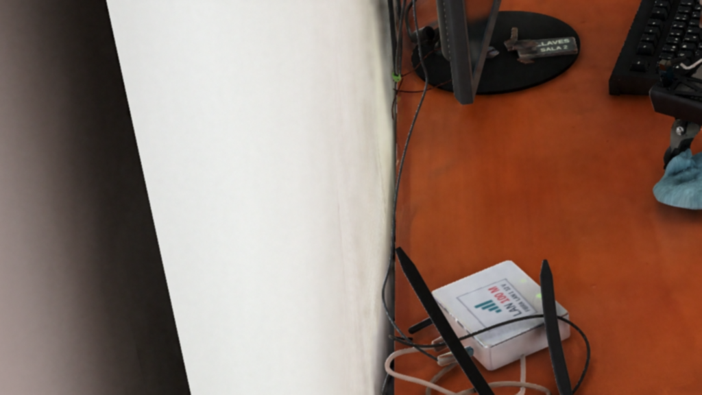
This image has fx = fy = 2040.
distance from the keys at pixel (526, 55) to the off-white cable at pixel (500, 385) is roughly 2.1 ft
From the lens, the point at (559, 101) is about 7.6 ft away.
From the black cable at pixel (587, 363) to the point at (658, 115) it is 1.5 ft.
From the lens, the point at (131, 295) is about 4.0 ft away.
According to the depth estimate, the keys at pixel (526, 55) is 7.8 ft from the camera.
